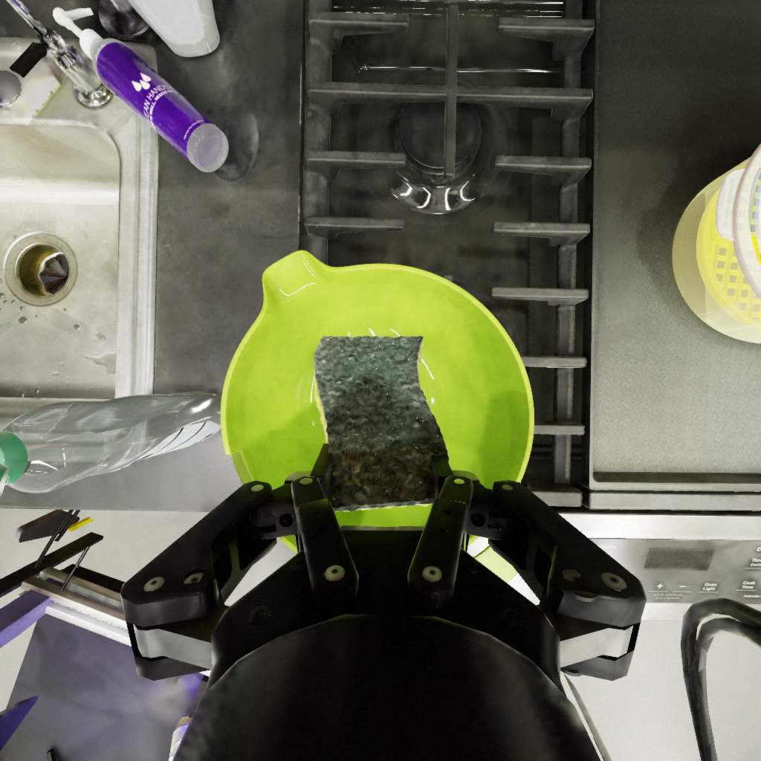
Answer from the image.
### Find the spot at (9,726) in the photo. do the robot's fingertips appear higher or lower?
Higher

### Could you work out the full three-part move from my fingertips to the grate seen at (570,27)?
Right by 16.2 centimetres; up by 31.4 centimetres; forward by 17.4 centimetres

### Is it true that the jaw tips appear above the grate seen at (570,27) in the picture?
No

